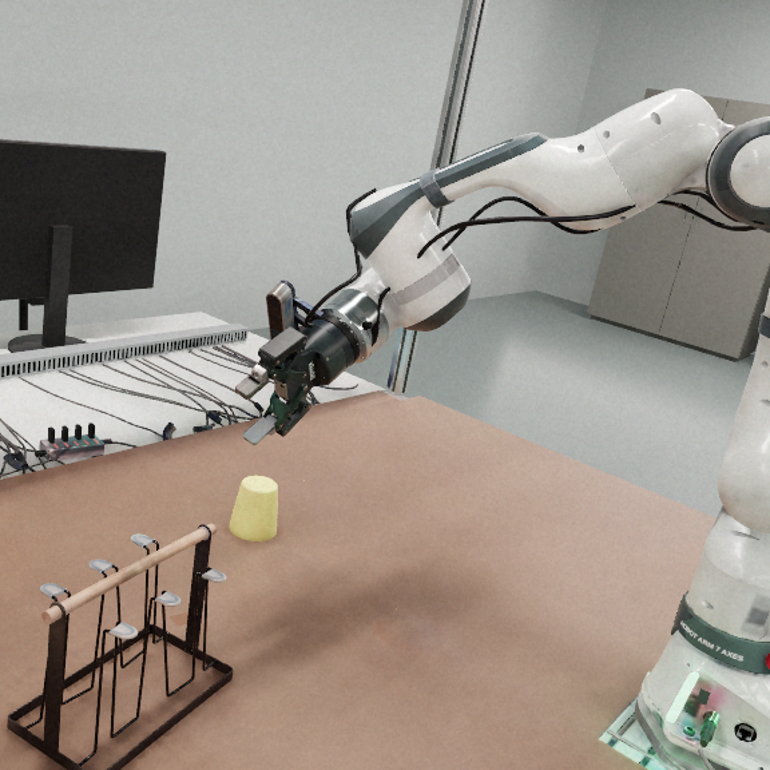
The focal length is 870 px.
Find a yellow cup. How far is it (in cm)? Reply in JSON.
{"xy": [262, 523], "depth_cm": 135.0}
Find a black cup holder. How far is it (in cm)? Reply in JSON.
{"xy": [60, 630], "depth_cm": 83.0}
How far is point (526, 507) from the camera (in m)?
1.64
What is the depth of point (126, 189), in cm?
209.9
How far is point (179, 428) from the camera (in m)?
1.76
